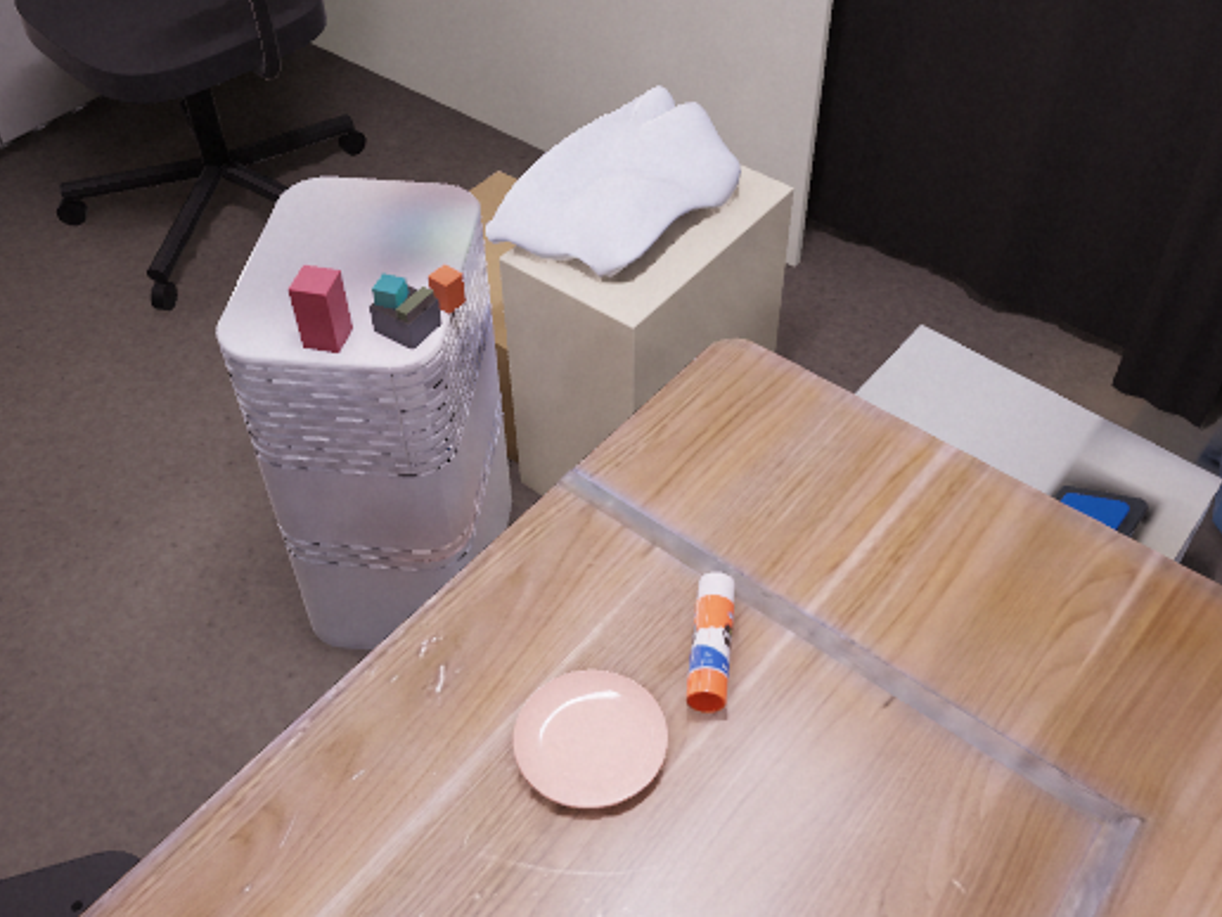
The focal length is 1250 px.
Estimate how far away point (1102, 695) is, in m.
0.840
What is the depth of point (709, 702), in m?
0.828
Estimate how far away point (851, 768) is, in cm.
80.0
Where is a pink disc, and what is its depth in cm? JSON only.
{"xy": [626, 728], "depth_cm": 81.4}
